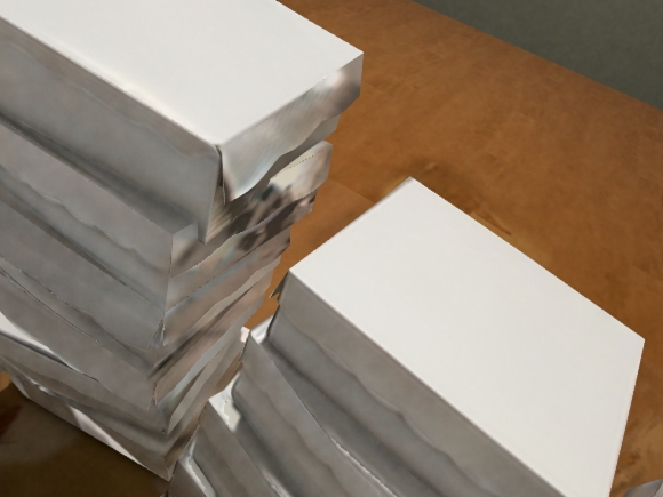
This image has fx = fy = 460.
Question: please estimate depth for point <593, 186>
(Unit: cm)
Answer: approximately 136.3 cm

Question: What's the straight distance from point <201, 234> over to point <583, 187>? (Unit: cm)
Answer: approximately 132.9 cm

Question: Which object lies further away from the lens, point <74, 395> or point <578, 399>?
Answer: point <74, 395>

